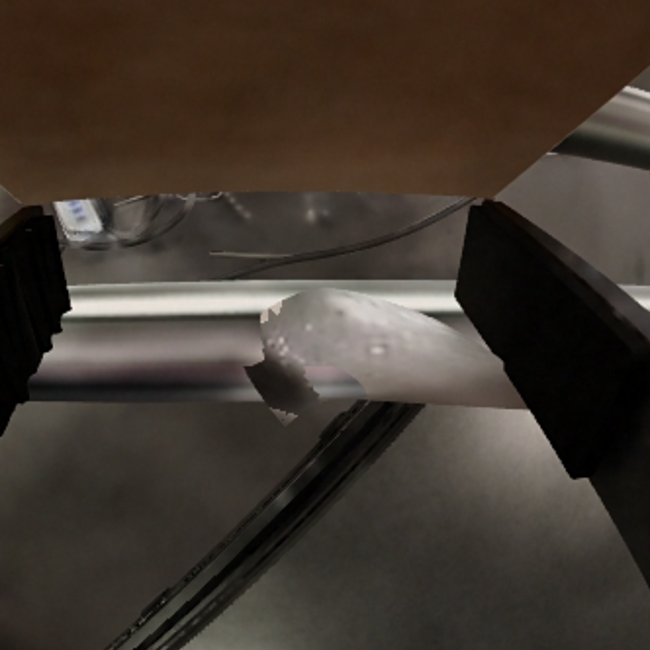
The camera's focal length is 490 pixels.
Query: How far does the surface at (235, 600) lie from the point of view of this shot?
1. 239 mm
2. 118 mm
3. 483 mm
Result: 1
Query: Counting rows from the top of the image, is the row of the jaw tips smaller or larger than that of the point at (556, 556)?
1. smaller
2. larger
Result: 1
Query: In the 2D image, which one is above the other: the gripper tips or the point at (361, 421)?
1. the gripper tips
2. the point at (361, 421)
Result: 1
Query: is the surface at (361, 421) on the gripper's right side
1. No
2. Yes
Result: 2
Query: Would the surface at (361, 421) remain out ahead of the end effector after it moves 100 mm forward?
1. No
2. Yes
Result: 2
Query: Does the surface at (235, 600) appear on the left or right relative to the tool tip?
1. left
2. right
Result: 1
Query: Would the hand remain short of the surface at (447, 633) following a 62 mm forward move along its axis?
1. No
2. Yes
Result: 1
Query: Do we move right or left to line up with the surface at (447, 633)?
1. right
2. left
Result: 1
